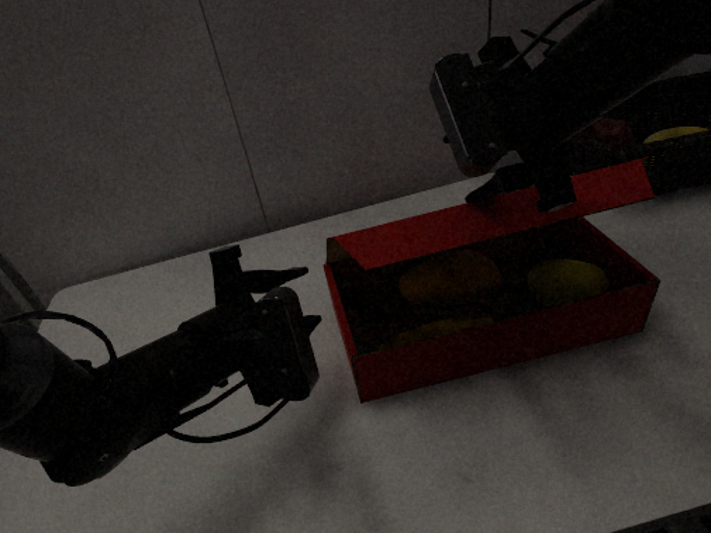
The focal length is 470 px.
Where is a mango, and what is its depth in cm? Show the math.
Location: (472, 284)
Endpoints: (400, 287), (498, 270)
Apparent size = √((498 - 400)² + (287 - 270)²) = 99 px
Physical size ≈ 11.9 cm
Depth = focal length × physical size / apparent size = 470 × 11.9 / 99 = 56.5 cm
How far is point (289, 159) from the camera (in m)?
0.769
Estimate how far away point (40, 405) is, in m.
0.235
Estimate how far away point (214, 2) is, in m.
0.623
